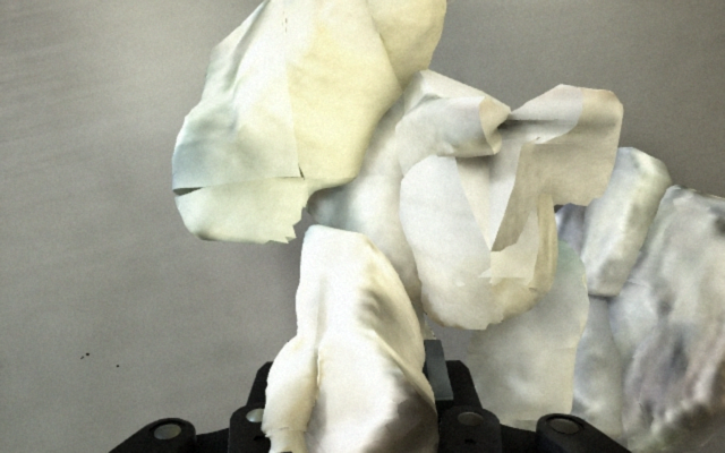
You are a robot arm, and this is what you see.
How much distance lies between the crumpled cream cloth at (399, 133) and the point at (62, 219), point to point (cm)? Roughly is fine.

21

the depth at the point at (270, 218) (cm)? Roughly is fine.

17

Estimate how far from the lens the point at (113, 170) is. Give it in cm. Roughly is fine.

32

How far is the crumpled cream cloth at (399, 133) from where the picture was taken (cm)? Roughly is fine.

17

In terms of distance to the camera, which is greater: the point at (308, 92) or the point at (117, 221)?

point at (117, 221)

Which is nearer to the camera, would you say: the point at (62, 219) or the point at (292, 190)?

point at (292, 190)

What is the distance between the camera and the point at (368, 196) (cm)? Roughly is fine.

18

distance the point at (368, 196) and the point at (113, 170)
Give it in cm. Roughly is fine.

18

